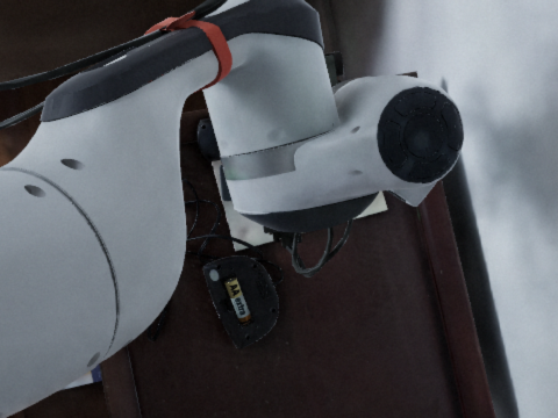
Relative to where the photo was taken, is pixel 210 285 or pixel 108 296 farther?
pixel 210 285

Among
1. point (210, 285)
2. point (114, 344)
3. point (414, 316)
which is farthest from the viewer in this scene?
point (414, 316)

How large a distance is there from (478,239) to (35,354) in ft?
2.301

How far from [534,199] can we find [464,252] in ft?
0.770

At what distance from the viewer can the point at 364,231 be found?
36.91 inches

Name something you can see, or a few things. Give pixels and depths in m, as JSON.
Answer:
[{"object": "battery", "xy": [237, 305], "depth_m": 0.867}]

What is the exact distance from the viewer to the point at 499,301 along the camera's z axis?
2.994 feet

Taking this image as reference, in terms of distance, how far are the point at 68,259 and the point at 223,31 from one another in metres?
0.218

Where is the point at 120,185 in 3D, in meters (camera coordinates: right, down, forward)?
(-0.078, -0.012, 0.387)

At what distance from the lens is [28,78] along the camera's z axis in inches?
19.50

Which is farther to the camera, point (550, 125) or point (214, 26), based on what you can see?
point (550, 125)

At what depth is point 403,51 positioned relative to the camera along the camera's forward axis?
1.084 m

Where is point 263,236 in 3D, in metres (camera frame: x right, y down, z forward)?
(-0.018, 0.032, 0.916)

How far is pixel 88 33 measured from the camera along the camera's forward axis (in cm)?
132.7

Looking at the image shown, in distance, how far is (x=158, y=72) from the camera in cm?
44.5

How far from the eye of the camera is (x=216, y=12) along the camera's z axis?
1.785 feet

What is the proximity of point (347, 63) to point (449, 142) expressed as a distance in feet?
2.907

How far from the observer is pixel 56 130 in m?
0.413
